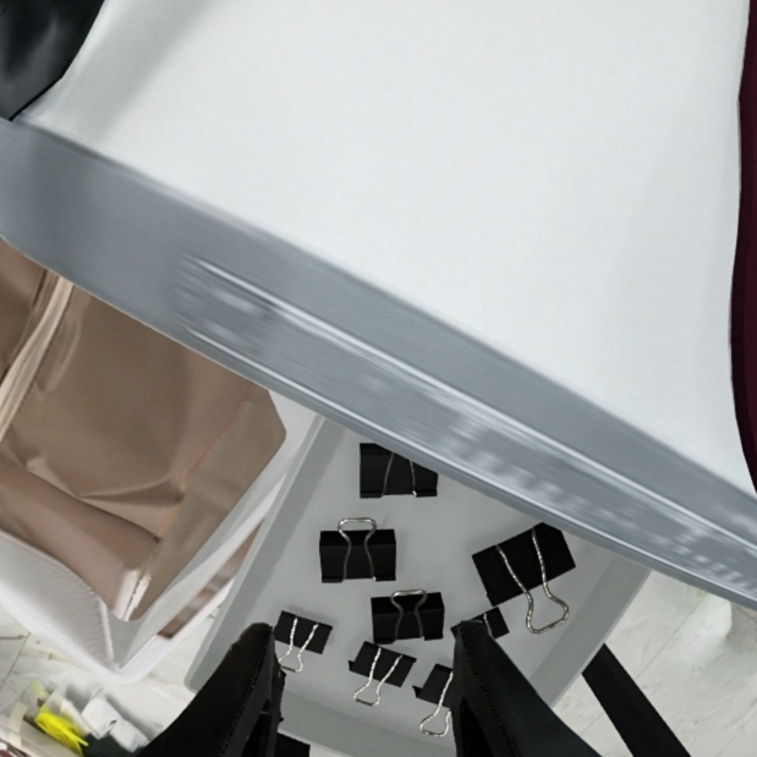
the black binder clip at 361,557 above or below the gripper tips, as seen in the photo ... above
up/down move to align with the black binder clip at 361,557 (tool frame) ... down 4 cm
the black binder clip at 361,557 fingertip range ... 8 cm
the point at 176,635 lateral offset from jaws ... left 10 cm
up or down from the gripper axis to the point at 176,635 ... down
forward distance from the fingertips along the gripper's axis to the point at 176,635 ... 11 cm
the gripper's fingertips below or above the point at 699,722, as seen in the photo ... above
